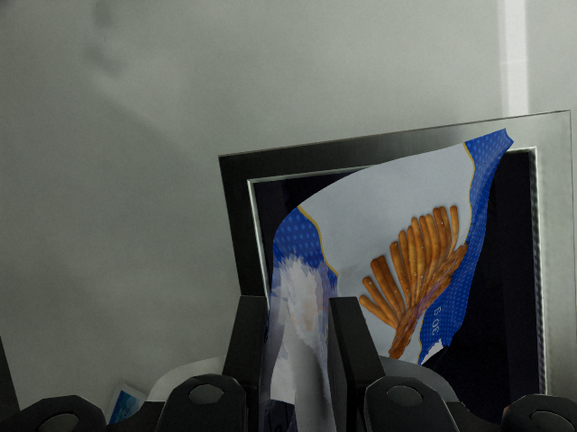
In camera coordinates, the spot at pixel (326, 412) has a depth of 0.10 metres.
In camera coordinates, the spot at pixel (84, 181) has a depth of 0.29 metres.
In camera coordinates, the spot at pixel (429, 47) has a depth of 0.22 metres.
In camera coordinates, the spot at pixel (57, 395) has a depth of 0.33 metres.
In camera coordinates, the spot at pixel (420, 277) has a depth of 0.17 metres.
In camera coordinates, the spot at pixel (210, 211) has a depth of 0.27 metres.
Relative to the camera, the spot at pixel (369, 219) sits at a depth of 0.14 metres.
